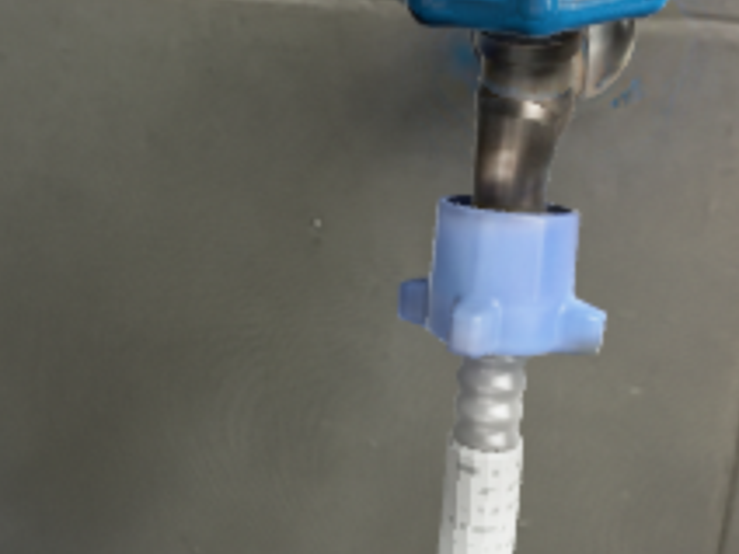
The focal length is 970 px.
Which one is more in the foreground, the light blue connector at (507, 263) or the spot at (336, 165)?
Answer: the light blue connector at (507, 263)
How much distance lies between the thin hose at (468, 503) and the light blue connector at (507, 263), point to point?
Answer: around 57 millimeters
Estimate depth: the spot at (388, 503).
Answer: around 367 millimeters
Compare the depth of the spot at (583, 231) and the thin hose at (468, 503). Which is farther?
Answer: the spot at (583, 231)
